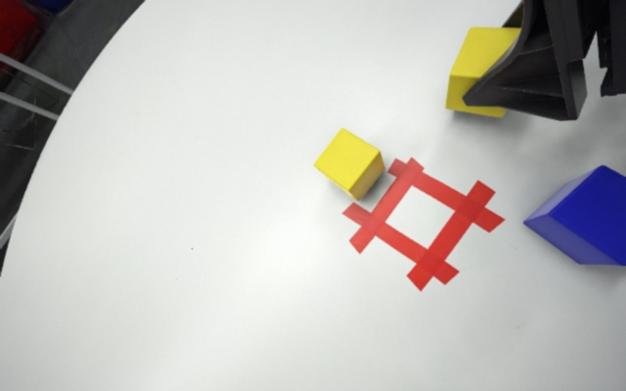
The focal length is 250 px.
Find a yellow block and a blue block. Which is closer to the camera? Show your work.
Yellow block: at (354, 174), depth ≈ 23.7 cm
Blue block: at (591, 235), depth ≈ 16.7 cm
Comparison: 16.7 < 23.7
Closer to the camera: blue block
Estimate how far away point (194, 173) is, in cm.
38.7
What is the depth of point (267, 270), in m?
0.303
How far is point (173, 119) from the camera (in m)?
0.436
